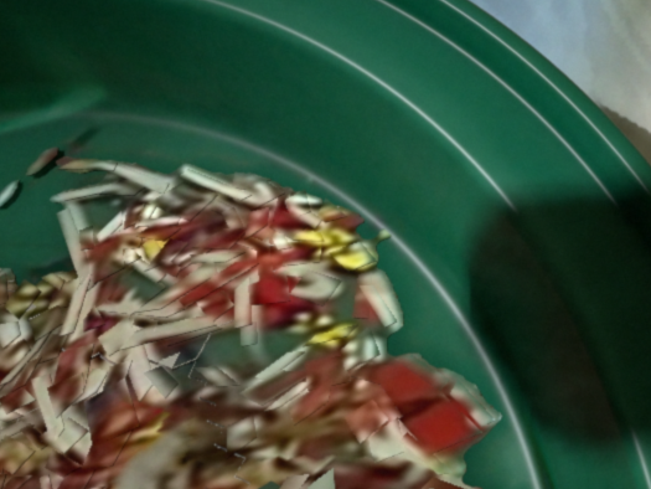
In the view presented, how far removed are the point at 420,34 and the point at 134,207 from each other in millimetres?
94

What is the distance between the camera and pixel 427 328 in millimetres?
187

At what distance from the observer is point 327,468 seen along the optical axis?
0.165m

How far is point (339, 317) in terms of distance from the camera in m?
0.187

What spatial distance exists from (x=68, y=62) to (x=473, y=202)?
0.131 meters

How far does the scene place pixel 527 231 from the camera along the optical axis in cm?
14.8

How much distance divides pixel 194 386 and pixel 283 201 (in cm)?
5.9

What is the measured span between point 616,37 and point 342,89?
113 millimetres

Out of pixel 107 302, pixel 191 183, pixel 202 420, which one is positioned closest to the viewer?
pixel 202 420

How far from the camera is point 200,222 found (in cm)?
20.5

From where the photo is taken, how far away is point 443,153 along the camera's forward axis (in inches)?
6.49

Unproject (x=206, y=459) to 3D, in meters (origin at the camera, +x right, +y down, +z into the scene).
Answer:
(-0.026, 0.049, 0.166)

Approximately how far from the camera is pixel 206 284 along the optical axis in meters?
0.189

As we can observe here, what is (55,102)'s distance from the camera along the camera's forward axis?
9.21 inches

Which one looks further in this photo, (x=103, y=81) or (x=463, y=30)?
(x=103, y=81)

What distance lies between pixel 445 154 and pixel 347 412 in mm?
66

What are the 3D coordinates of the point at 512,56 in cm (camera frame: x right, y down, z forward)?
(4.2, -4.2, 15.7)

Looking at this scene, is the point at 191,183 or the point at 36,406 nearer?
the point at 36,406

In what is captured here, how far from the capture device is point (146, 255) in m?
0.199

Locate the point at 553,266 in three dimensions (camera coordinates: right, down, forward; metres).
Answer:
(0.047, 0.004, 0.143)

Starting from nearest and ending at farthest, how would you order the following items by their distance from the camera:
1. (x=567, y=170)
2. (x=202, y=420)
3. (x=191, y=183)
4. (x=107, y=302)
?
1. (x=567, y=170)
2. (x=202, y=420)
3. (x=107, y=302)
4. (x=191, y=183)

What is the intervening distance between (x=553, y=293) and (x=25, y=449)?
0.120 m
